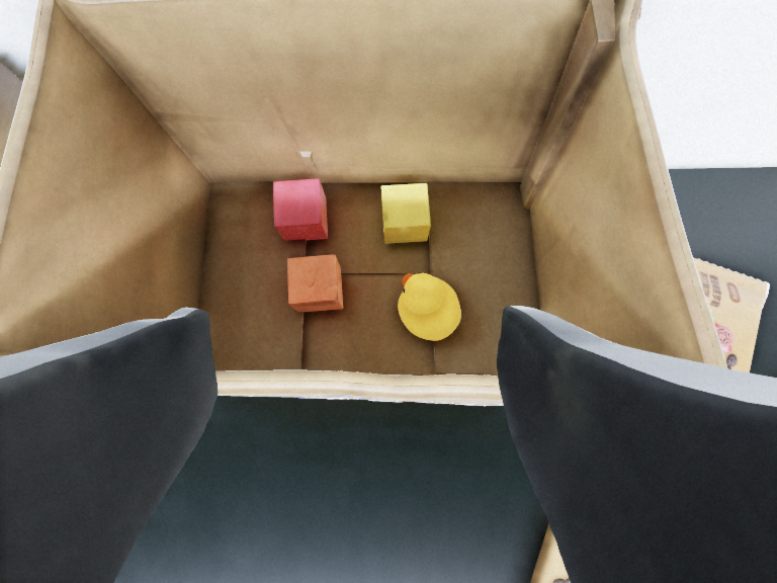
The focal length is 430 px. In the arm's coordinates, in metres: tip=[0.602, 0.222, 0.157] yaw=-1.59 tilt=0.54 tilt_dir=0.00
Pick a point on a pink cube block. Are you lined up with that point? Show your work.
Pink cube block: pixel (294, 209)
Spot straight below the gripper: (382, 376)
Offset right in the image ≈ -0.065 m
Offset up in the image ≈ 0.120 m
Image right, in the arm's axes = (cos(yaw), sin(yaw)) = (cos(-1.59), sin(-1.59)) = (-0.019, -1.000)
Image up, in the arm's axes = (-sin(yaw), cos(yaw)) = (1.000, -0.019)
Move = offset right × image right + offset up × image up = -0.065 × (-0.019, -1.000) + 0.120 × (1.000, -0.019) = (0.121, 0.063) m
Goal = tip + move = (0.602, 0.222) + (0.121, 0.063) = (0.723, 0.285) m
Distance to move = √(0.121² + 0.063²) = 0.136 m
Lined up (within 0.02 m)? 0.136 ≥ 0.02, so no
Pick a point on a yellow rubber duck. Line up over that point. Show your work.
Yellow rubber duck: pixel (429, 316)
Spot straight below the gripper: (382, 376)
Offset right in the image ≈ 0.034 m
Offset up in the image ≈ 0.042 m
Image right, in the arm's axes = (cos(yaw), sin(yaw)) = (cos(-1.59), sin(-1.59)) = (-0.019, -1.000)
Image up, in the arm's axes = (-sin(yaw), cos(yaw)) = (1.000, -0.019)
Move = offset right × image right + offset up × image up = 0.034 × (-0.019, -1.000) + 0.042 × (1.000, -0.019) = (0.041, -0.035) m
Goal = tip + move = (0.602, 0.222) + (0.041, -0.035) = (0.643, 0.187) m
Distance to move = √(0.041² + (-0.035)²) = 0.054 m
Lined up already (within 0.02 m)? 0.054 ≥ 0.02, so no
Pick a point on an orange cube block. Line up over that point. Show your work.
Orange cube block: pixel (310, 286)
Spot straight below the gripper: (382, 376)
Offset right in the image ≈ -0.051 m
Offset up in the image ≈ 0.061 m
Image right, in the arm's axes = (cos(yaw), sin(yaw)) = (cos(-1.59), sin(-1.59)) = (-0.019, -1.000)
Image up, in the arm's axes = (-sin(yaw), cos(yaw)) = (1.000, -0.019)
Move = offset right × image right + offset up × image up = -0.051 × (-0.019, -1.000) + 0.061 × (1.000, -0.019) = (0.062, 0.050) m
Goal = tip + move = (0.602, 0.222) + (0.062, 0.050) = (0.664, 0.272) m
Distance to move = √(0.062² + 0.050²) = 0.080 m
Lined up already (within 0.02 m)? 0.080 ≥ 0.02, so no
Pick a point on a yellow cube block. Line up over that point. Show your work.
Yellow cube block: pixel (413, 206)
Spot straight below the gripper: (382, 376)
Offset right in the image ≈ 0.023 m
Offset up in the image ≈ 0.121 m
Image right, in the arm's axes = (cos(yaw), sin(yaw)) = (cos(-1.59), sin(-1.59)) = (-0.019, -1.000)
Image up, in the arm's axes = (-sin(yaw), cos(yaw)) = (1.000, -0.019)
Move = offset right × image right + offset up × image up = 0.023 × (-0.019, -1.000) + 0.121 × (1.000, -0.019) = (0.121, -0.025) m
Goal = tip + move = (0.602, 0.222) + (0.121, -0.025) = (0.723, 0.197) m
Distance to move = √(0.121² + (-0.025)²) = 0.124 m
Lined up already (within 0.02 m)? 0.124 ≥ 0.02, so no
